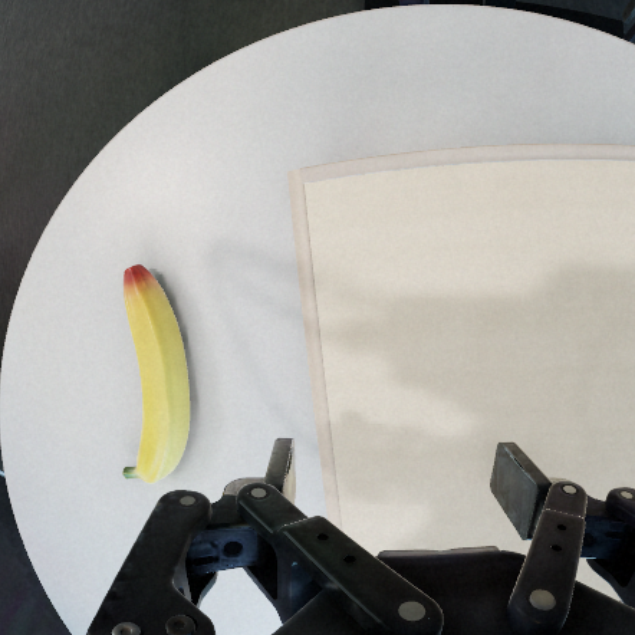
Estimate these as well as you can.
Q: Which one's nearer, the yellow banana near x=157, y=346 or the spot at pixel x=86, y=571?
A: the yellow banana near x=157, y=346
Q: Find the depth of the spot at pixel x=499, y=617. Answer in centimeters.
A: ~6.6 centimeters
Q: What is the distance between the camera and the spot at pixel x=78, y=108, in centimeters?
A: ~124.3 centimeters
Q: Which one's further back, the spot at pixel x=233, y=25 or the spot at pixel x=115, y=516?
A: the spot at pixel x=233, y=25
